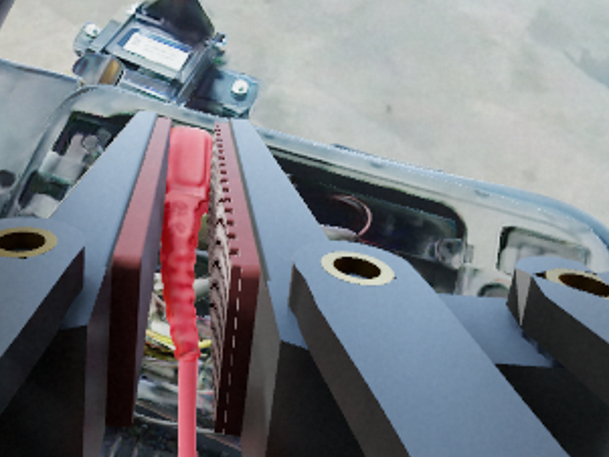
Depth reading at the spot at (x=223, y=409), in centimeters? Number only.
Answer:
7
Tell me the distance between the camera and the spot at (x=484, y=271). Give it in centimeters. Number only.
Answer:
29
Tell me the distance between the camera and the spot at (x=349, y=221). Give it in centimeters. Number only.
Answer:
33
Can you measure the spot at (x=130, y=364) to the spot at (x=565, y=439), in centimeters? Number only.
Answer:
4
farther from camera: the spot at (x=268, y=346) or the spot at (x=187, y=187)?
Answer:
spot at (x=187, y=187)
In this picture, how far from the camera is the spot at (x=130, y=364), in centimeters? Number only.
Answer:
6
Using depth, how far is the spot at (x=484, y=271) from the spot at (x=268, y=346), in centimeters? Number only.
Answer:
25
